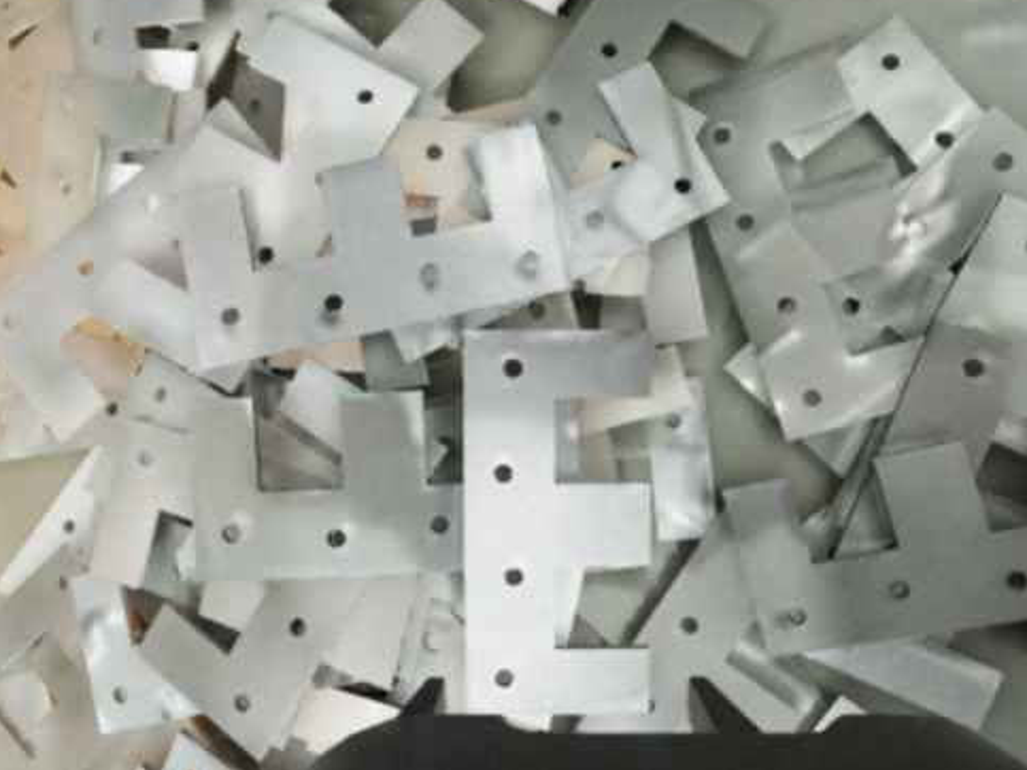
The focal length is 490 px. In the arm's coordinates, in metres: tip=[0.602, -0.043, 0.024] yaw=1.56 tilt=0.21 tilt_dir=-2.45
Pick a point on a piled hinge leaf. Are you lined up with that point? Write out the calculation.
Piled hinge leaf: at (143, 505)
Where the gripper would land: (569, 673)
Gap right in the picture ≈ -0.127 m
Gap up in the picture ≈ 0.039 m
Picture right, in the arm's axes = (cos(yaw), sin(yaw)) = (cos(1.56), sin(1.56)) = (0.011, 1.000)
Picture up, in the arm's axes = (-sin(yaw), cos(yaw)) = (-1.000, 0.011)
Move = gap right · picture right + gap up · picture up = -0.127 · (0.011, 1.000) + 0.039 · (-1.000, 0.011) = (-0.040, -0.127) m
Goal = tip + move = (0.602, -0.043) + (-0.040, -0.127) = (0.562, -0.170) m
Length of the move = √((-0.040)² + (-0.127)²) = 0.133 m
Lined up (within 0.02 m)? 0.133 ≥ 0.02, so no
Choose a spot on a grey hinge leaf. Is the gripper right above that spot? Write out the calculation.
Grey hinge leaf: at (607, 524)
Where the gripper would land: (569, 673)
Gap right in the picture ≈ 0.011 m
Gap up in the picture ≈ 0.039 m
Picture right, in the arm's axes = (cos(yaw), sin(yaw)) = (cos(1.56), sin(1.56)) = (0.011, 1.000)
Picture up, in the arm's axes = (-sin(yaw), cos(yaw)) = (-1.000, 0.011)
Move = gap right · picture right + gap up · picture up = 0.011 · (0.011, 1.000) + 0.039 · (-1.000, 0.011) = (-0.039, 0.011) m
Goal = tip + move = (0.602, -0.043) + (-0.039, 0.011) = (0.563, -0.032) m
Length of the move = √((-0.039)² + 0.011²) = 0.041 m
Lined up (within 0.02 m)? 0.041 ≥ 0.02, so no
